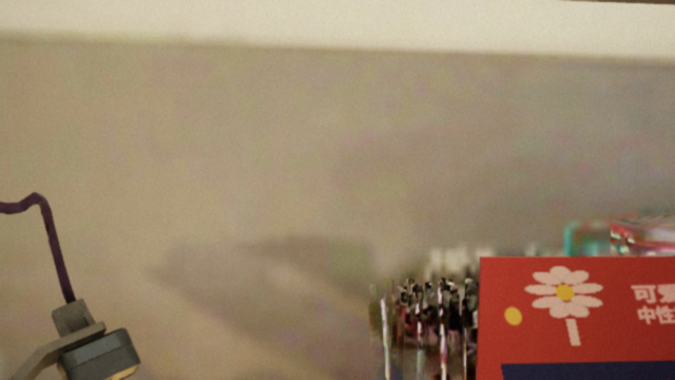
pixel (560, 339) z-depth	899 millimeters
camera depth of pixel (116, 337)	812 millimeters
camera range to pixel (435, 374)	916 millimeters
